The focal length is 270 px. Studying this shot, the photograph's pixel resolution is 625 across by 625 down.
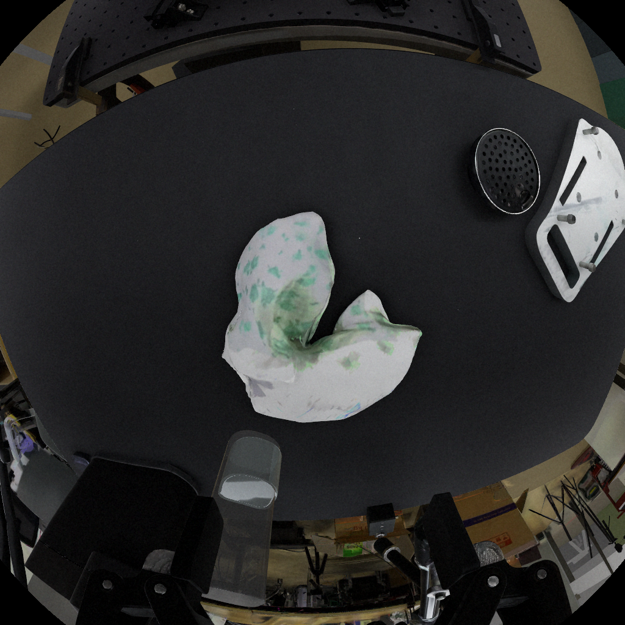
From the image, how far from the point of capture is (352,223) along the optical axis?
249mm

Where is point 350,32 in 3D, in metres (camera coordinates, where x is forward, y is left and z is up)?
(0.187, -0.041, 0.309)

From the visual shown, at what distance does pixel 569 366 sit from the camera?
31.1 centimetres

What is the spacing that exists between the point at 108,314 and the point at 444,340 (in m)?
0.410

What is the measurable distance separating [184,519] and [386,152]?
21.68 inches

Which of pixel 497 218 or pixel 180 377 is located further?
pixel 180 377

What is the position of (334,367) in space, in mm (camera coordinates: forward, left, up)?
(237, -20, -48)

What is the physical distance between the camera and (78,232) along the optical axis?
244 mm

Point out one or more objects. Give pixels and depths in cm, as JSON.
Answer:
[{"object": "white board", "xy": [592, 192], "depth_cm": 20.0}, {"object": "black round perforated dish", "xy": [515, 187], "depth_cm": 20.0}]

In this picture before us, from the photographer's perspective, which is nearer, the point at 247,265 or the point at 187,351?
the point at 247,265

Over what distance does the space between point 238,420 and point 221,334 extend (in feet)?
0.402

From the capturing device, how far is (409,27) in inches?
6.49

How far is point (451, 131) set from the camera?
214 millimetres

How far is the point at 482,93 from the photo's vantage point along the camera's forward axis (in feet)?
0.635

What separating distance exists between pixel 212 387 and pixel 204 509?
0.248 meters

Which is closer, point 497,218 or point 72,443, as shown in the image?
point 497,218

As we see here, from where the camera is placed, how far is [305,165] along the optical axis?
0.757 feet

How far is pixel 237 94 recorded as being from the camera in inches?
8.01
